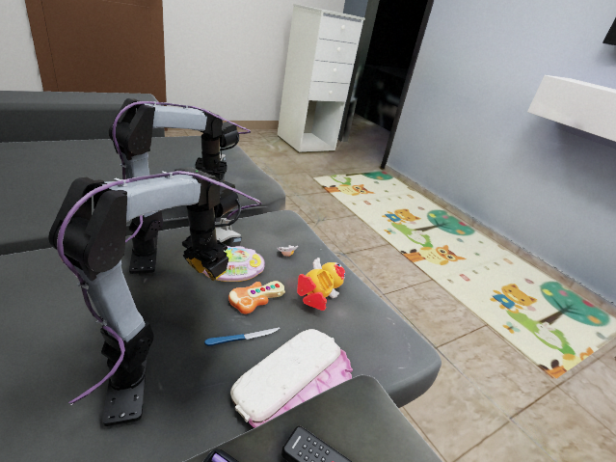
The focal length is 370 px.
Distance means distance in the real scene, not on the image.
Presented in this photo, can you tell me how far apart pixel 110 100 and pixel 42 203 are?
835mm

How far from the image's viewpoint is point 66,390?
768mm

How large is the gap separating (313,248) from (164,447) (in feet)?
2.546

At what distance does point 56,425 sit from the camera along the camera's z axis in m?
0.707

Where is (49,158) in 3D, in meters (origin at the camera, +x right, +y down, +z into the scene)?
(-1.109, -0.311, 1.585)

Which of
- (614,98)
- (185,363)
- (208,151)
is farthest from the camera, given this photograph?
(614,98)

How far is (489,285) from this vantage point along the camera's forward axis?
205.2cm

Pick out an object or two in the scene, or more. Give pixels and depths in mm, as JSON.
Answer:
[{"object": "blue handled knife", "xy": [246, 337], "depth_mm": 943}, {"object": "yellow toy duck", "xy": [329, 274], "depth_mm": 1108}]

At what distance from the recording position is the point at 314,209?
249.4 centimetres

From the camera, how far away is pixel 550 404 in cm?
144.1

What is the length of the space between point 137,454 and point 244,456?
0.264 m

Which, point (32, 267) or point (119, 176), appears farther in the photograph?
point (119, 176)

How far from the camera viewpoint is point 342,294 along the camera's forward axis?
1.141 metres

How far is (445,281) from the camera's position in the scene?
2.025 meters

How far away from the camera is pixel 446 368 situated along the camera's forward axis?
151.0 cm

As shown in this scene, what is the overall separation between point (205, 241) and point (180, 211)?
0.620 m

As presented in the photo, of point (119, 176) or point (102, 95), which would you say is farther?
point (102, 95)

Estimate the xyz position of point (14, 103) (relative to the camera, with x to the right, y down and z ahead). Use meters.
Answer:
(-1.318, -0.573, 1.662)
